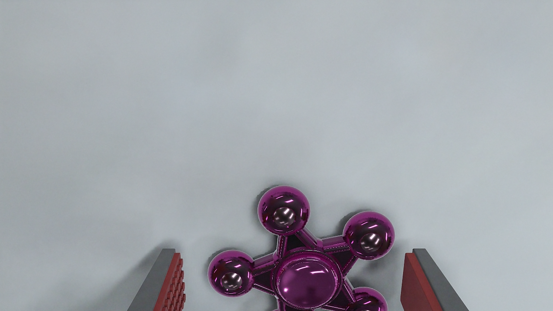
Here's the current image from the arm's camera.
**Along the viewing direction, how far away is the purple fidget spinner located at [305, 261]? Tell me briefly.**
Close to 7.0 inches.

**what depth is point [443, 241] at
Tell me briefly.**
7.5 inches or so.

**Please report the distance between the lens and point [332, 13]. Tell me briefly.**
Looks like 6.4 inches.

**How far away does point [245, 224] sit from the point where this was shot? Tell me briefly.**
About 7.4 inches.

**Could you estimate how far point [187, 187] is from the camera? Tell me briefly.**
The camera is 7.2 inches from point [187, 187].

